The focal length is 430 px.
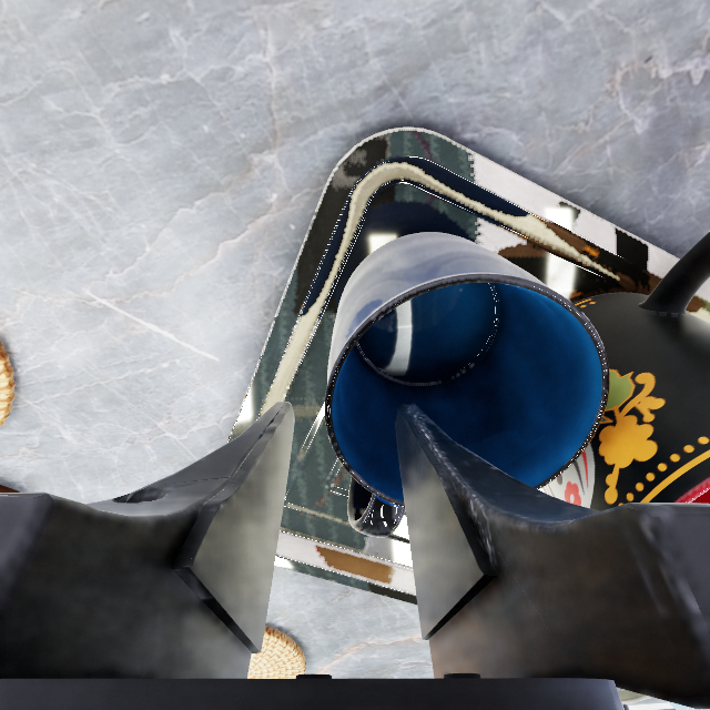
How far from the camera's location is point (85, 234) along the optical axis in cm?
19.4

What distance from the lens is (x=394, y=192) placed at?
18.7cm

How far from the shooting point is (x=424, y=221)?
0.632ft

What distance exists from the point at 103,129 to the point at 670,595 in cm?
22.1

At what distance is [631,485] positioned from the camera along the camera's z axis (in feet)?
0.430

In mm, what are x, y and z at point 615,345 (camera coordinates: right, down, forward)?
(103, -4, 170)

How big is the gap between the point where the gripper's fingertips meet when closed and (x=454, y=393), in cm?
8.8

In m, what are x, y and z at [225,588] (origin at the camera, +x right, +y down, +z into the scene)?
(-0.022, 0.040, 0.073)

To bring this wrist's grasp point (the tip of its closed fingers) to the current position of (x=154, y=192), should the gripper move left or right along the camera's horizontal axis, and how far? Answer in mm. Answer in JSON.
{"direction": "left", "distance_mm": 84}

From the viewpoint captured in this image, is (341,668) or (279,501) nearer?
(279,501)

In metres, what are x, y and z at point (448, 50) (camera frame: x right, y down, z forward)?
(0.036, -0.118, 0.167)

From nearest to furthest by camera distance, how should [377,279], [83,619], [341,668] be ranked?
[83,619]
[377,279]
[341,668]

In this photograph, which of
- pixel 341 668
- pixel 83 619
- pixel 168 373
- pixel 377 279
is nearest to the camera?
pixel 83 619

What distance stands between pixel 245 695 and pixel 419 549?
0.312ft

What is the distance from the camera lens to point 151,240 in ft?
0.642

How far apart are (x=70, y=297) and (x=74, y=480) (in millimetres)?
118

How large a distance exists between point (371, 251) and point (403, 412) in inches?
3.57

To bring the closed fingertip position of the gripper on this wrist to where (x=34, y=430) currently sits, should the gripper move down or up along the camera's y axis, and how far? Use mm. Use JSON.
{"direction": "down", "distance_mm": 29}

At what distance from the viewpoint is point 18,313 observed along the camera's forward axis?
21.0 centimetres

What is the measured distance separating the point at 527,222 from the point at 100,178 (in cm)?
18.5

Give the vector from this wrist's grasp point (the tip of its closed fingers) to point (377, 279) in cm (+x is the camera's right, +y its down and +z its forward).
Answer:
(1.1, -3.9, 0.3)

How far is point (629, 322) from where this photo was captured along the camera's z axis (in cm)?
17.8

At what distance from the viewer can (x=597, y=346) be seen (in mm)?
126

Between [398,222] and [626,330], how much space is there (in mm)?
105

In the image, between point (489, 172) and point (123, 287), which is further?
point (123, 287)

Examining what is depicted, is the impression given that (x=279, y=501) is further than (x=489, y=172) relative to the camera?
No

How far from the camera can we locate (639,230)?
0.651 feet
